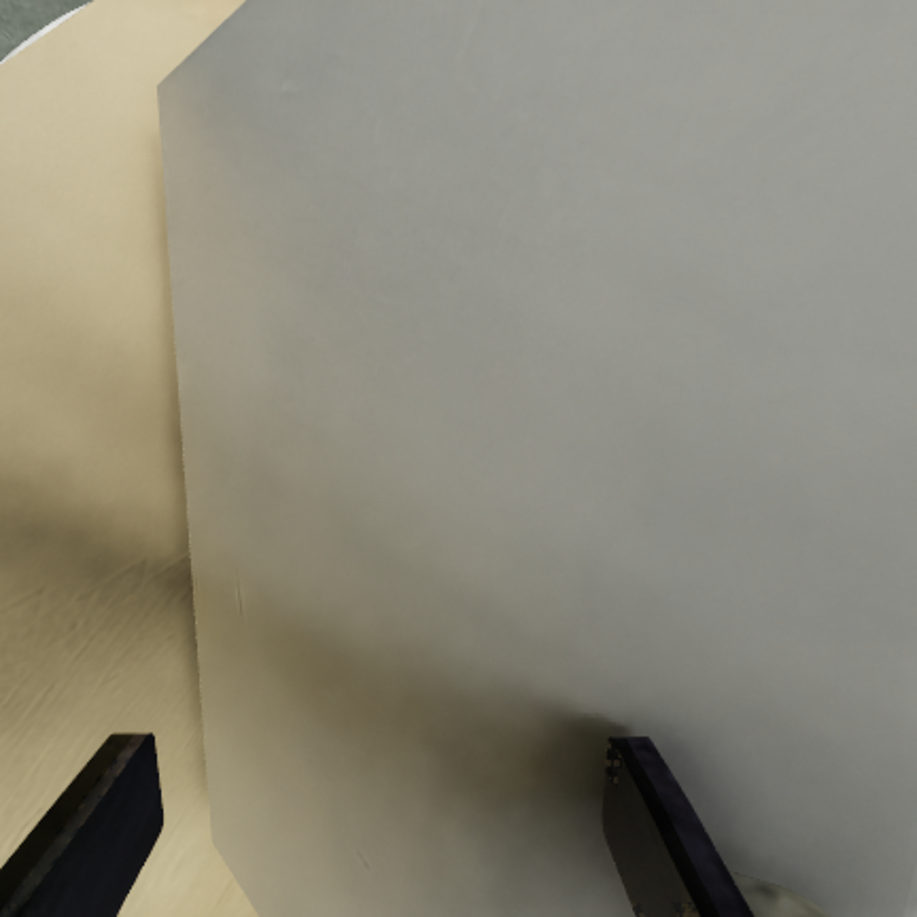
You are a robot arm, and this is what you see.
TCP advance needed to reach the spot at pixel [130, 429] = 17 cm
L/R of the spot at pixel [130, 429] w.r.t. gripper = left
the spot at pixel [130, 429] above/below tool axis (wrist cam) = up: 4 cm
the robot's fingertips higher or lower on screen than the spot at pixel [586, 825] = higher
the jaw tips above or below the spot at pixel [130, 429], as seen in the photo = below
